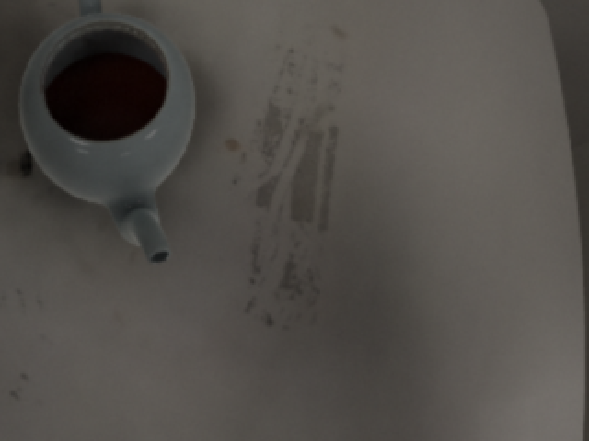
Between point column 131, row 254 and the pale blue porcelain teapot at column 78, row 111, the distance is 0.071 m.
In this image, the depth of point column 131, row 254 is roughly 0.206 m.
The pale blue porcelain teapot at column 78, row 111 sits 0.171 m from the camera.
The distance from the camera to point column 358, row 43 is 0.285 m.
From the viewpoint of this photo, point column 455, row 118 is 0.305 m away.
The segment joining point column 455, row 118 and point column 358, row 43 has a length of 0.091 m.
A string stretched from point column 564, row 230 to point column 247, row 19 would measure 0.298 m.
